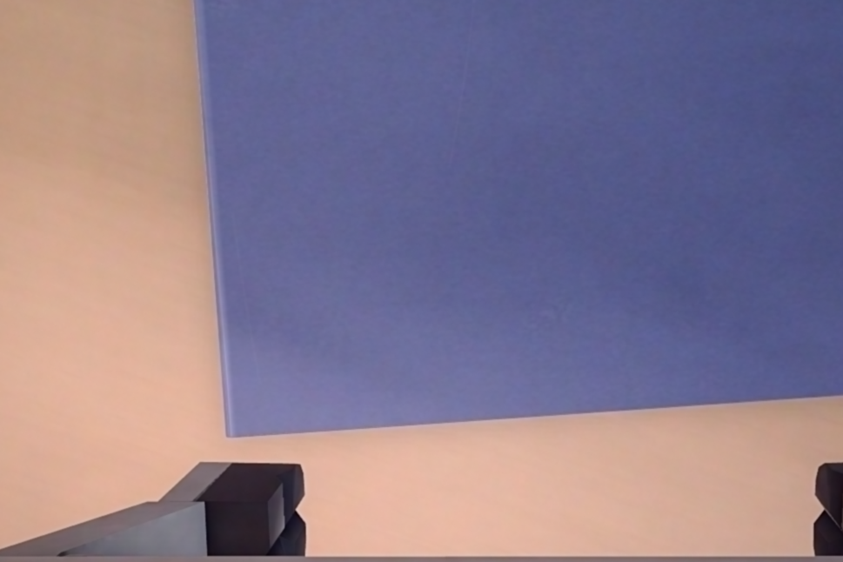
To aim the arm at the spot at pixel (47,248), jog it 13 cm to the left and 3 cm up.
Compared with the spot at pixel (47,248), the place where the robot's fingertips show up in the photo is lower.
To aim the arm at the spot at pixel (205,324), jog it 9 cm to the left and 1 cm up.
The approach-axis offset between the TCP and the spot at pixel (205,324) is 9 cm.
